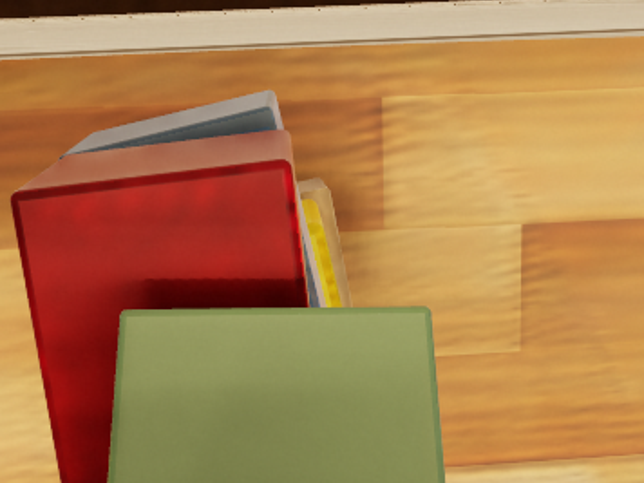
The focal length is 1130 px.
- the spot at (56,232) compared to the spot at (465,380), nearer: The spot at (56,232)
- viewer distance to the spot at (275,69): 0.243 meters
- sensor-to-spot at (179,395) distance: 0.100 meters
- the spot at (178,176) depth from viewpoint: 0.115 meters
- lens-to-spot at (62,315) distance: 0.117 meters
